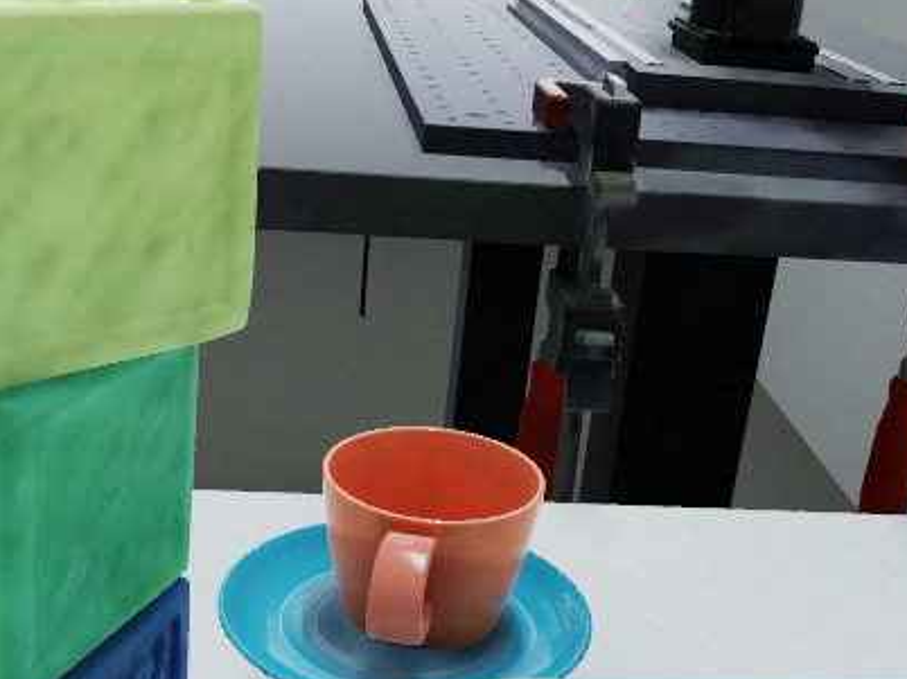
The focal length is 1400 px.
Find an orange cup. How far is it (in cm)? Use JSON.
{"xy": [400, 501], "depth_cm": 39.3}
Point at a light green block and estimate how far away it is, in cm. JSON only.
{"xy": [16, 240], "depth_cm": 19.4}
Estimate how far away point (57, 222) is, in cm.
19.8
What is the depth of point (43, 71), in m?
0.189
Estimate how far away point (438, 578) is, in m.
0.345
